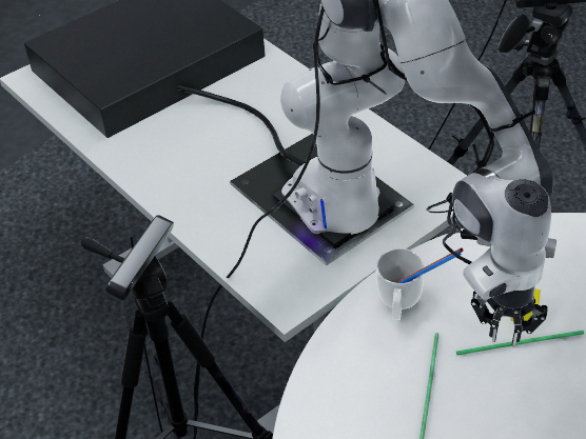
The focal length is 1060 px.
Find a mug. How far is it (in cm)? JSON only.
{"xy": [394, 266], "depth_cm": 210.1}
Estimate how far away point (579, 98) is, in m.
3.730
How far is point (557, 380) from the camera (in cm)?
196.1
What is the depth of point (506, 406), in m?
1.920
